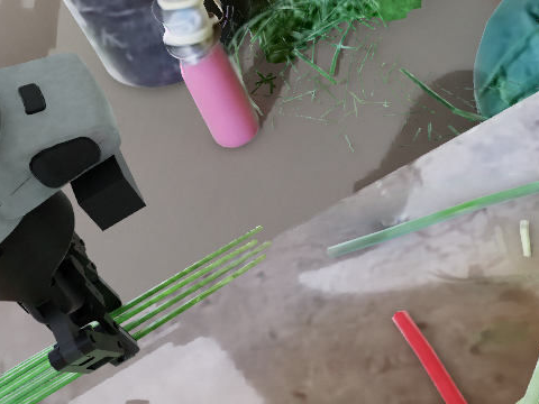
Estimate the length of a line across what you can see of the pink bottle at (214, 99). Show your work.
Actual size ≈ 7.1 cm
Opposite edges: (198, 108), (244, 86)
Size in pixels = √((244 - 198)² + (108 - 86)²) = 51 px
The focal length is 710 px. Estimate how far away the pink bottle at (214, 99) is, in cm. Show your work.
Depth = focal length × actual size / size in pixels = 710 × 7.1 / 51 = 98.8 cm
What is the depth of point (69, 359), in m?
0.377
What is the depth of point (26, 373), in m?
0.498
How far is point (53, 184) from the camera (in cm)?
32.9
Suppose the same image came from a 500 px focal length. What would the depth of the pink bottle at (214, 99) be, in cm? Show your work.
Depth = focal length × actual size / size in pixels = 500 × 7.1 / 51 = 69.6 cm
